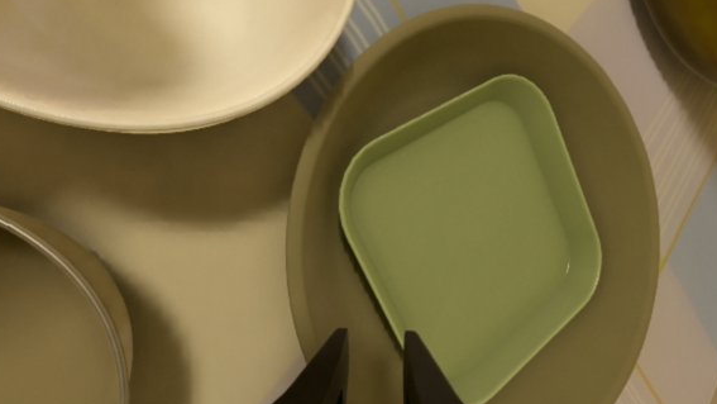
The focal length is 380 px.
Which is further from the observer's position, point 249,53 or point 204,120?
point 249,53

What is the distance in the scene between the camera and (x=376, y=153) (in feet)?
0.547

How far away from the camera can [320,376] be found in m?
0.075

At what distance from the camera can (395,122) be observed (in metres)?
0.184

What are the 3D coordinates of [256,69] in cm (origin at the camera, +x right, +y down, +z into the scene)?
(-3.6, -4.6, 13.5)

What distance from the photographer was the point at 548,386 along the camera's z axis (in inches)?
7.93

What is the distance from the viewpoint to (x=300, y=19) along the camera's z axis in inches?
5.27

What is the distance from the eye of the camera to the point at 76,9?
0.418 ft

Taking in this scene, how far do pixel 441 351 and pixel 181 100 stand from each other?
157 millimetres

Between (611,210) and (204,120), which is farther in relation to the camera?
(611,210)

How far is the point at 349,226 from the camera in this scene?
0.158 m

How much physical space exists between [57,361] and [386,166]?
5.51 inches

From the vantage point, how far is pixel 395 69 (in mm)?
162

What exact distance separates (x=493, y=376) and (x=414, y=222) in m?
0.086

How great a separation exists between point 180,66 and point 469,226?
0.479ft

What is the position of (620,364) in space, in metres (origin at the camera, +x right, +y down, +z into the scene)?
(0.138, 0.085, 0.199)

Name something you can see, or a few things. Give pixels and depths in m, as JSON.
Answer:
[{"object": "green plate", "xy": [460, 180], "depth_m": 0.193}]

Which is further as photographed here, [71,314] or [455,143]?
[455,143]
